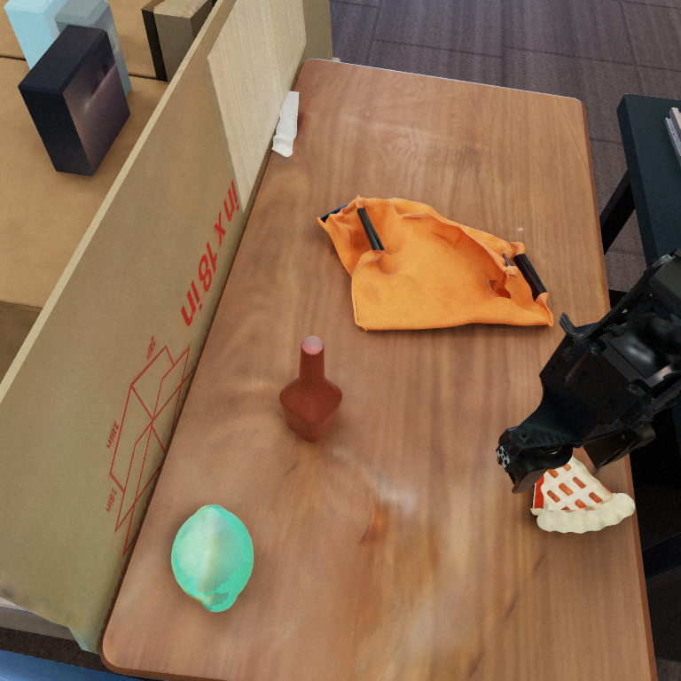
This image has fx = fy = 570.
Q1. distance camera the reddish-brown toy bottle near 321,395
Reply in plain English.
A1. Estimated at 37.4 cm.

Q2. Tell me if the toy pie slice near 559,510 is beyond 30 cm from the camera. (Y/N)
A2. Y

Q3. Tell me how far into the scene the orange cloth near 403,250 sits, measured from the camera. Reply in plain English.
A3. Looks like 50.6 cm.

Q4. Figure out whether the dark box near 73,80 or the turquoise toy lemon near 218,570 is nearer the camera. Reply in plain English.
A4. It's the turquoise toy lemon.

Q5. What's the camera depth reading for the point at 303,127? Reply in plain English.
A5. Looks like 61.8 cm.

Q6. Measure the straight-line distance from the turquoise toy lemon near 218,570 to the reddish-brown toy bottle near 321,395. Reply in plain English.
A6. Roughly 12.2 cm in a straight line.

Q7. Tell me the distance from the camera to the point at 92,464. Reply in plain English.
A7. It's roughly 31.8 cm from the lens.

